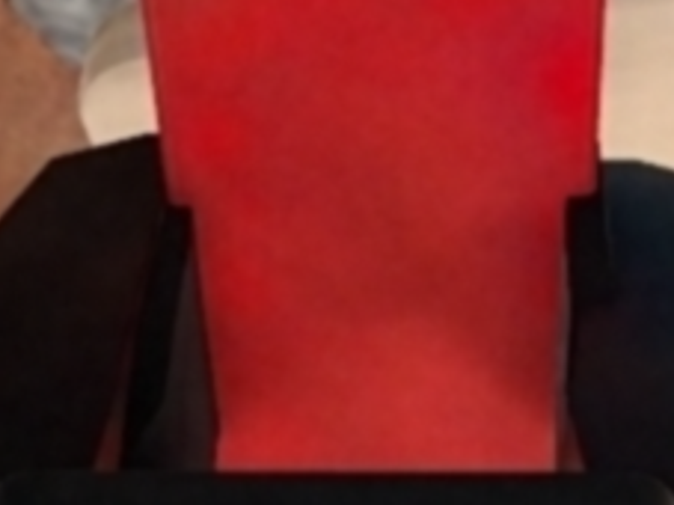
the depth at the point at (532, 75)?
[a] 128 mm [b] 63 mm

[a]

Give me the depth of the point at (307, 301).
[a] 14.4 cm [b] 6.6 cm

[a]

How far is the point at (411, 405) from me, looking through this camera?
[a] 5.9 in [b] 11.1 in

[a]

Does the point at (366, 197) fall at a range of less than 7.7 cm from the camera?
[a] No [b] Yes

[a]

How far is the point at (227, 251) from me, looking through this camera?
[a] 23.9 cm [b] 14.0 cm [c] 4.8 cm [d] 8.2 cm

[b]

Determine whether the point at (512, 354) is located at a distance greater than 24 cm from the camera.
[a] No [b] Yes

[a]

